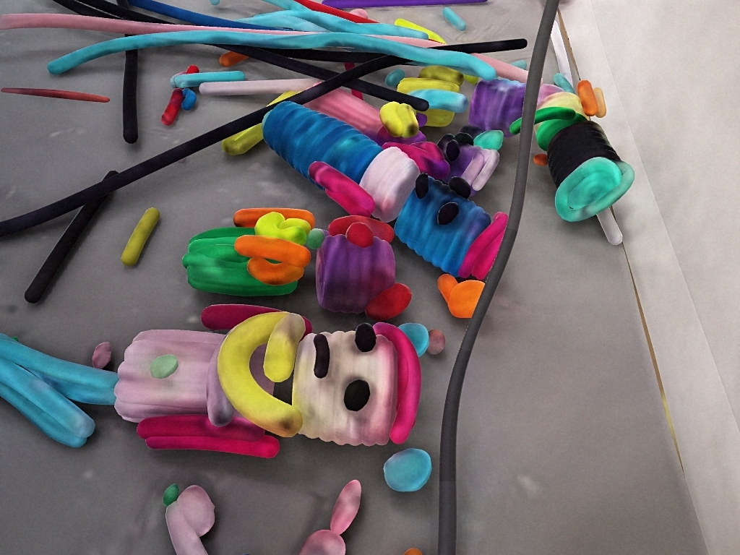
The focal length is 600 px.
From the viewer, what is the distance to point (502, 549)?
0.602ft

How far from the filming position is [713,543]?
0.660ft

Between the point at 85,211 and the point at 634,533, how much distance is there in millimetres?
233

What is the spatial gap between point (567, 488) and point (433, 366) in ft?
0.200

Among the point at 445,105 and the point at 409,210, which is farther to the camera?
the point at 445,105

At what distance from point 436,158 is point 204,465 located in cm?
16.2

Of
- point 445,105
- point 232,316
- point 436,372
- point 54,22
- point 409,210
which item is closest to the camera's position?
point 232,316

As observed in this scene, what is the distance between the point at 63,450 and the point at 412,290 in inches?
5.39

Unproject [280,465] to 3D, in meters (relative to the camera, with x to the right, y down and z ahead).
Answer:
(-0.028, 0.058, 0.188)

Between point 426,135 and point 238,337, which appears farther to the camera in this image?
point 426,135

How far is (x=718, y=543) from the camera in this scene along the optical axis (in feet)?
0.659

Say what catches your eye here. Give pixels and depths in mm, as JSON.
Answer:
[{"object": "black doll", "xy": [581, 147], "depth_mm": 284}, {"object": "long black pipe cleaner", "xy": [183, 150], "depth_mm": 265}, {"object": "dark grey power cord", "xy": [513, 222], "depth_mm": 169}, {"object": "light blue strand", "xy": [337, 37], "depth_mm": 315}, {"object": "blue doll", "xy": [458, 225], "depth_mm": 240}, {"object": "pink doll", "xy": [345, 376], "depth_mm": 172}]

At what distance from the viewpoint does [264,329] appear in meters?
0.178

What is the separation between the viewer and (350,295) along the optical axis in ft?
0.715

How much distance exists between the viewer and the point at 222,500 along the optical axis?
0.583 feet

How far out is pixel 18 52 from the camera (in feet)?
1.074

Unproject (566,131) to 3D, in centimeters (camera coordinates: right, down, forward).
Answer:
(9.6, -7.1, 29.4)

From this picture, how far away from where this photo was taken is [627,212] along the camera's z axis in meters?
0.315
